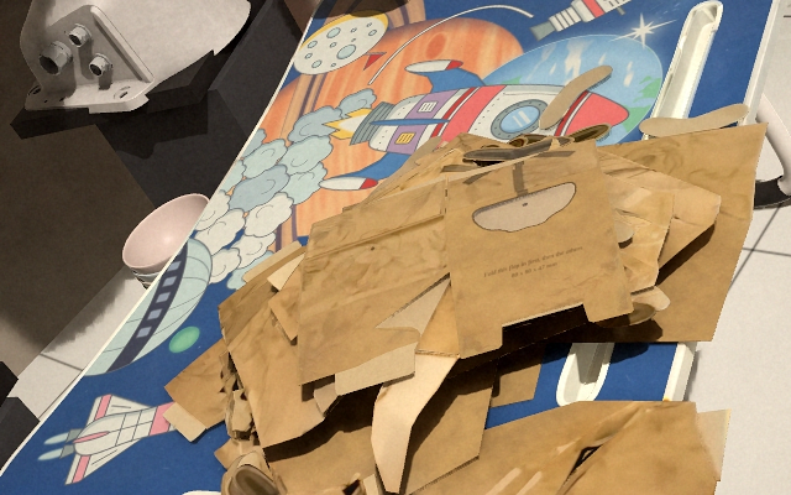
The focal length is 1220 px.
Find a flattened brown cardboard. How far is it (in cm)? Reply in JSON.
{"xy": [514, 224], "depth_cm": 59.3}
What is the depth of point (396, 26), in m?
0.923
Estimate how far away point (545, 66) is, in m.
0.789
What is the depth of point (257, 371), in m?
0.622
